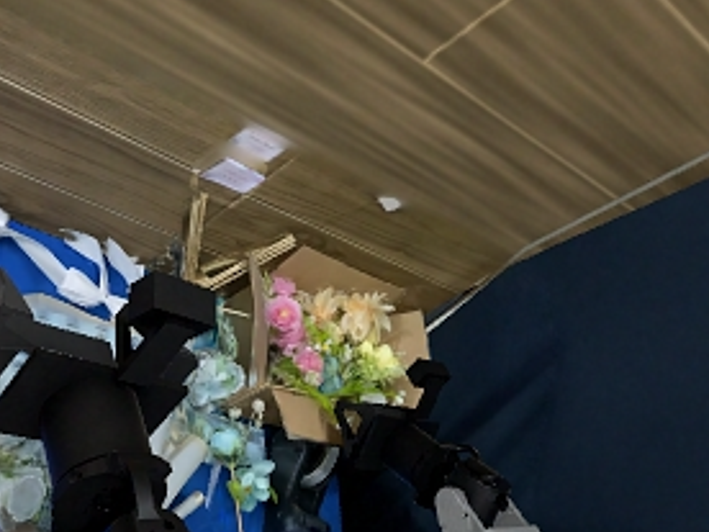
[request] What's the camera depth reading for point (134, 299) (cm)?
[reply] 47.8
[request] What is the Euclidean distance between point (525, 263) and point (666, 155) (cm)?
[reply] 25.3
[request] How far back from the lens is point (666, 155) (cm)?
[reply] 109.9
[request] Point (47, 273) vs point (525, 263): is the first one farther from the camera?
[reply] No.
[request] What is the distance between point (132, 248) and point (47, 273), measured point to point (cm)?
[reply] 12.0
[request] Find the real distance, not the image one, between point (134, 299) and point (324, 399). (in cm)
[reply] 70.6
